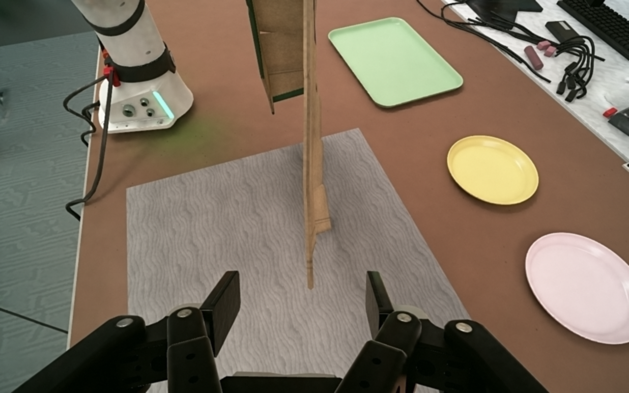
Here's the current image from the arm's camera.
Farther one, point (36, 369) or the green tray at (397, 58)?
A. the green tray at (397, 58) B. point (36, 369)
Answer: B
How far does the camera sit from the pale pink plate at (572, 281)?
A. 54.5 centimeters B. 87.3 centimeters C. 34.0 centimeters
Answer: A
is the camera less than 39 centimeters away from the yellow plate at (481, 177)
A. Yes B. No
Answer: B
